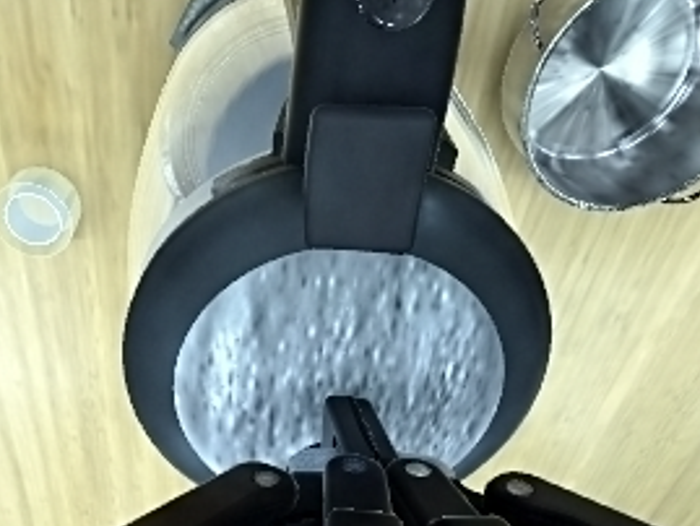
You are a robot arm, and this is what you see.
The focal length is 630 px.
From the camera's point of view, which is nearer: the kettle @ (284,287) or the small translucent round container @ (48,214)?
kettle

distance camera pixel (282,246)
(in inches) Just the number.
6.0

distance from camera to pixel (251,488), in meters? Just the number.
0.108

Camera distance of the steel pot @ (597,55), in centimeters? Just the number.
39.5

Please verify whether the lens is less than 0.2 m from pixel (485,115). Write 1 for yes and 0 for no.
0

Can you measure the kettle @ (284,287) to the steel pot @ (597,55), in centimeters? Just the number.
30.3

